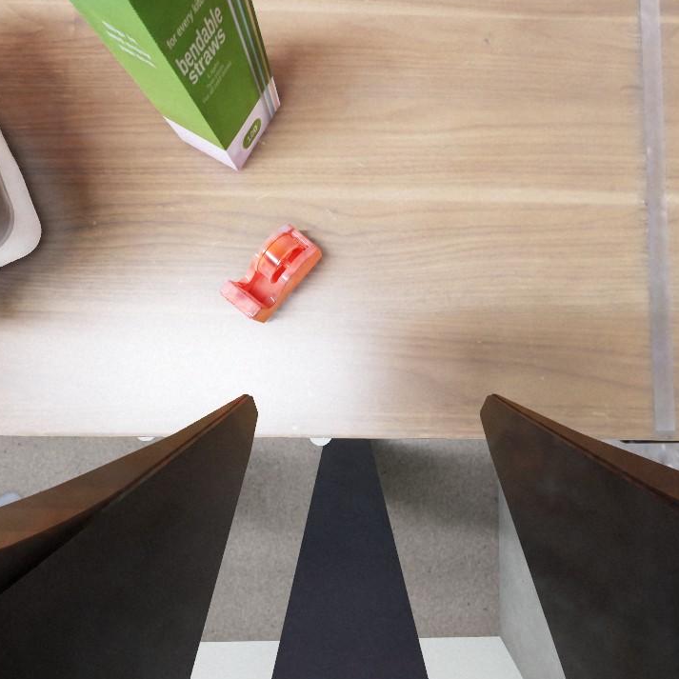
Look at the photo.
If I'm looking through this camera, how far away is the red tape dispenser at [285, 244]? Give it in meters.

0.278 m

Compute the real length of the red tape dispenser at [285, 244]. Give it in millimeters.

82 mm

